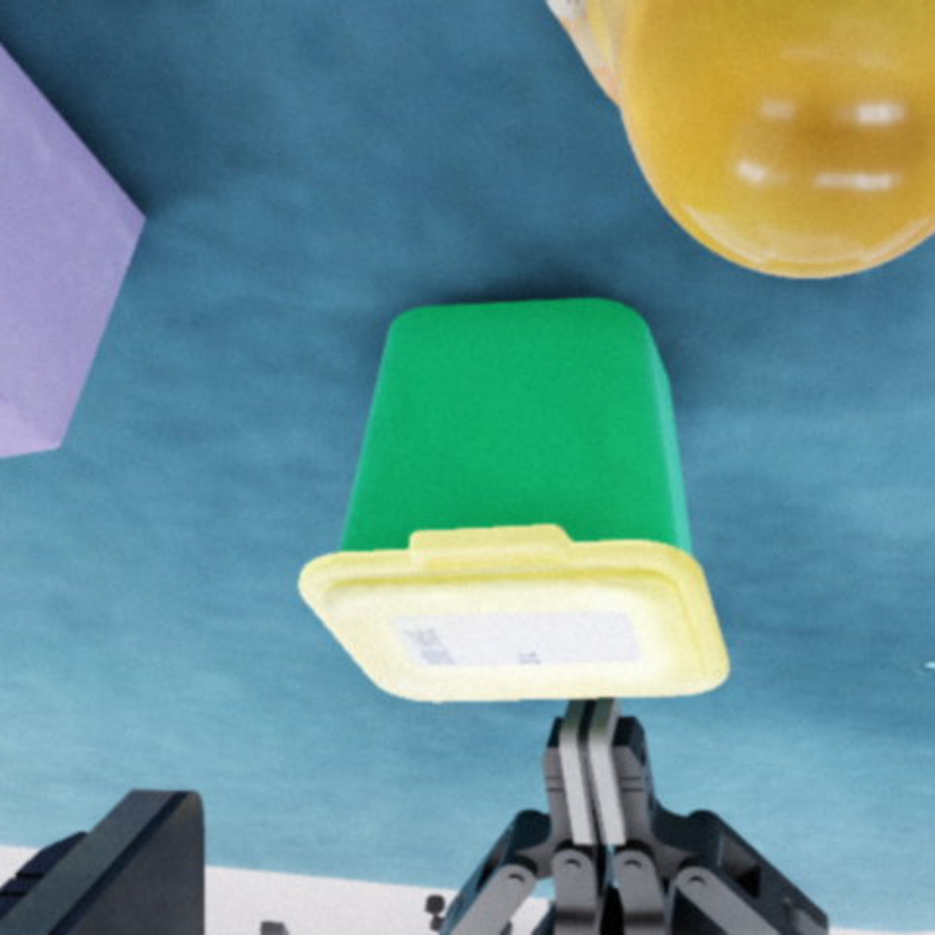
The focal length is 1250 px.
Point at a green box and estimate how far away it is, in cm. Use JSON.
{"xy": [587, 538], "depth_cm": 26.3}
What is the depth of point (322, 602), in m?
0.28
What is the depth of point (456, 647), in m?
0.29
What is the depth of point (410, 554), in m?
0.26
